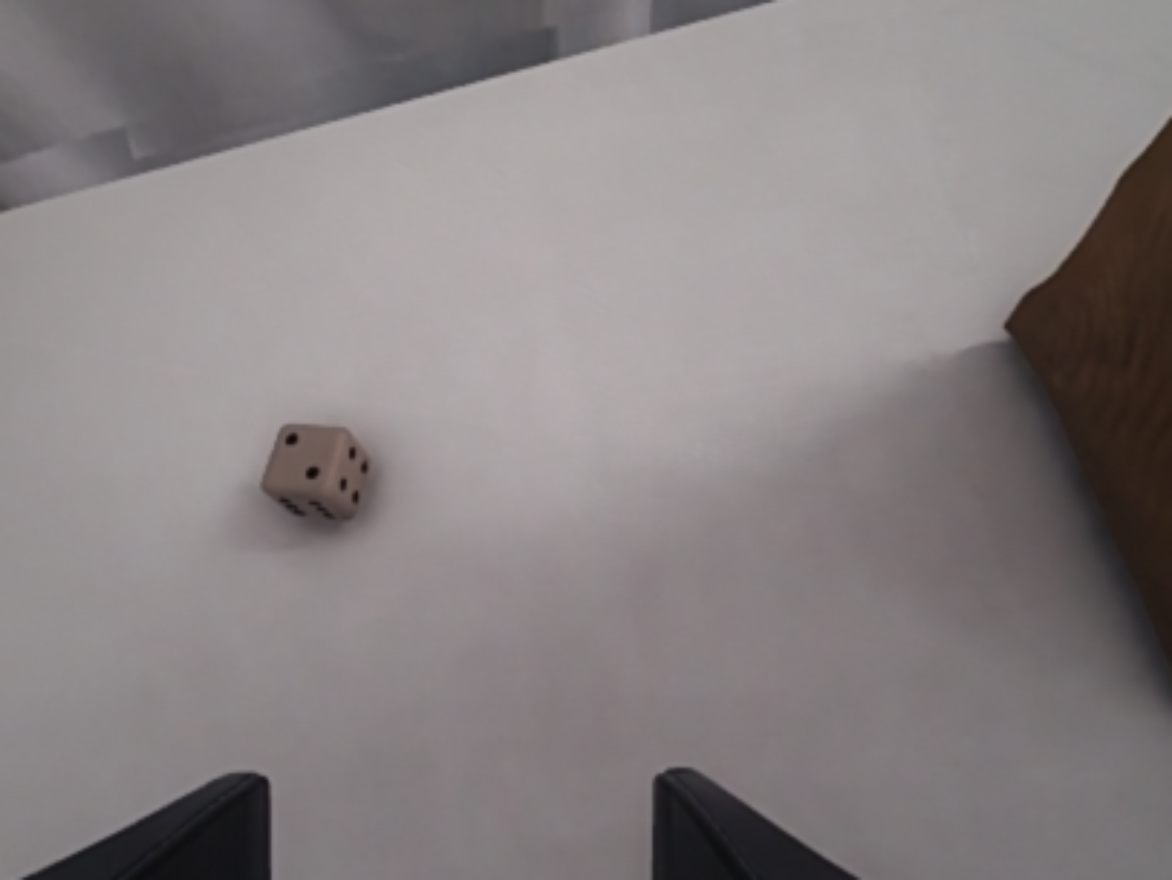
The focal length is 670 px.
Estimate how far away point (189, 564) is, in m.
0.269
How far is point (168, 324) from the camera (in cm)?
33.6
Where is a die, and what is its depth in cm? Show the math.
Location: (304, 454)
Edges: (268, 457), (364, 484)
Apparent span = sqrt((364 - 268)^2 + (484 - 457)^2) = 100 px
Physical span: about 3.7 cm
Distance from the camera = focal length * physical span / apparent span = 670 * 3.7 / 100 = 24.8 cm
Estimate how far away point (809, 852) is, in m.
0.070
